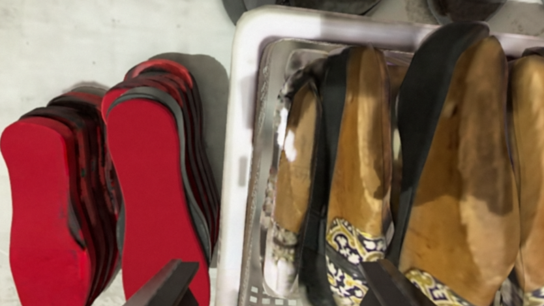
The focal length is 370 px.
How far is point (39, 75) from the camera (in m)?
0.374
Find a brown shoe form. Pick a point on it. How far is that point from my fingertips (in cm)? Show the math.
Where the fingertips would meet: pixel (279, 279), depth: about 16.0 cm
Brown shoe form: pixel (454, 224), depth: about 17.6 cm
Ahead = object depth - fingertip depth = 17.6 - 16.0 = 1.6 cm
Right of the fingertips: about 8.4 cm
Down from the fingertips: about -1.9 cm
Distance = sqrt(ahead^2 + right^2 + down^2) = sqrt(1.6^2 + 8.4^2 + (-1.9)^2) = 8.8 cm
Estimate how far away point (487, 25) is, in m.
0.181
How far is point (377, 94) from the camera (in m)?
0.233
